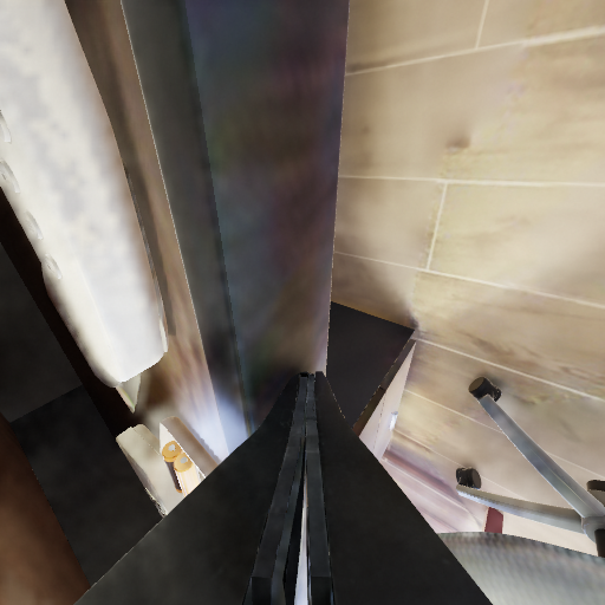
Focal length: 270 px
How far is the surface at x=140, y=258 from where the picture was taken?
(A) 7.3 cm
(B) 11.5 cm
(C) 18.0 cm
A
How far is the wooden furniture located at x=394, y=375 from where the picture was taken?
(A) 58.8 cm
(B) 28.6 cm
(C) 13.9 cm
A
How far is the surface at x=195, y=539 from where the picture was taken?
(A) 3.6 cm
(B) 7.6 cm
A
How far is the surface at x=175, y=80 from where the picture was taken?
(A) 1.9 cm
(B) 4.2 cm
B
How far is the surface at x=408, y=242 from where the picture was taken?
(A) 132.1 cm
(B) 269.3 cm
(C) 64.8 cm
C
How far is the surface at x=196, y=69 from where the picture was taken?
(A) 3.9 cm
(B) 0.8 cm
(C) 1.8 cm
A
